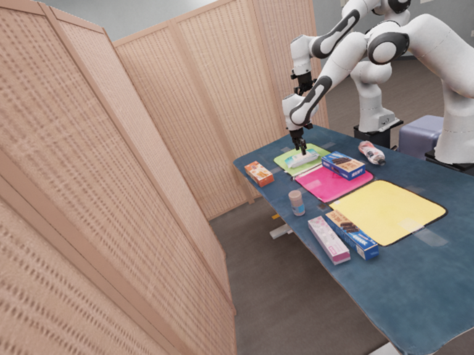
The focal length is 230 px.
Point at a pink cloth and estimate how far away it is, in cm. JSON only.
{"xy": [332, 190], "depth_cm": 107.3}
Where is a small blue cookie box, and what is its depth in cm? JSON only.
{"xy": [354, 241], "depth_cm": 75.8}
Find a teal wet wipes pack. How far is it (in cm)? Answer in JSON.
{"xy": [290, 163], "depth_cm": 133.7}
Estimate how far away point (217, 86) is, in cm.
178.5
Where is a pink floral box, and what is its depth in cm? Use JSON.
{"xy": [319, 228], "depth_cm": 86.0}
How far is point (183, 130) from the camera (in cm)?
188.2
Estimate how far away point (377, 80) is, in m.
1.171
